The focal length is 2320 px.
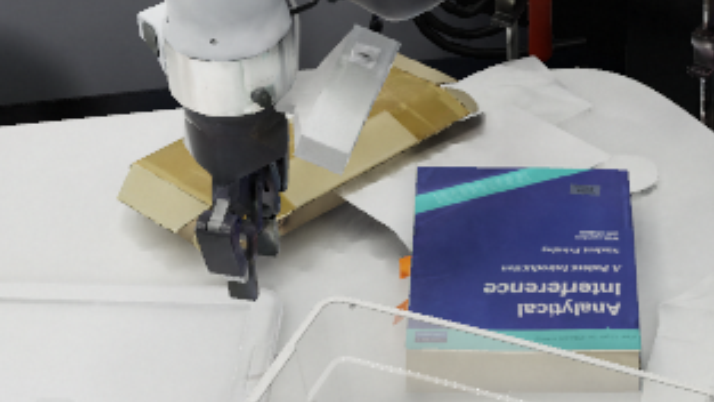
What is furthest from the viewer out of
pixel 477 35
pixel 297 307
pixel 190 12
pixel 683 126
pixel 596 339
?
pixel 477 35

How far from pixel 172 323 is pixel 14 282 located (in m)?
0.146

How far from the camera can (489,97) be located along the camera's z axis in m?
2.142

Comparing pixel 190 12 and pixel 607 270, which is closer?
pixel 190 12

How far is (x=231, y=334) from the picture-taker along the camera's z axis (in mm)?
1885

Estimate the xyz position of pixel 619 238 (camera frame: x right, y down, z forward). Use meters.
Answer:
(0.216, 0.031, 1.904)

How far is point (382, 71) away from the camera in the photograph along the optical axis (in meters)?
1.619

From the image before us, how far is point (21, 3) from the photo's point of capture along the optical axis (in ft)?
10.505

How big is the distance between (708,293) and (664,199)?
139 millimetres

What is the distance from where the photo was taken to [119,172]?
2083 millimetres

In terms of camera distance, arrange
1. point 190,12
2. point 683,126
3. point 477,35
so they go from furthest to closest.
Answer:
1. point 477,35
2. point 683,126
3. point 190,12

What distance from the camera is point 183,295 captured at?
1920mm

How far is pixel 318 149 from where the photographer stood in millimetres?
1556

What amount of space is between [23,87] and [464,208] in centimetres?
146.6

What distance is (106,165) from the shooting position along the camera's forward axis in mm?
2092

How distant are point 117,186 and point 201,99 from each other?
50.5 centimetres

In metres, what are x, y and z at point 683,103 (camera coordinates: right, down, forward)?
(0.323, -0.096, 2.285)

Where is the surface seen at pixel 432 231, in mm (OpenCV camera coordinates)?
(62, 26, 1918)

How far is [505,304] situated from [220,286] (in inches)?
10.04

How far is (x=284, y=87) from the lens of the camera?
1590 mm

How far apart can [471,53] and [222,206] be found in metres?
1.310

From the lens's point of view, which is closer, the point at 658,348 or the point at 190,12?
the point at 190,12

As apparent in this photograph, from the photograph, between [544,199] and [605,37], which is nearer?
[544,199]
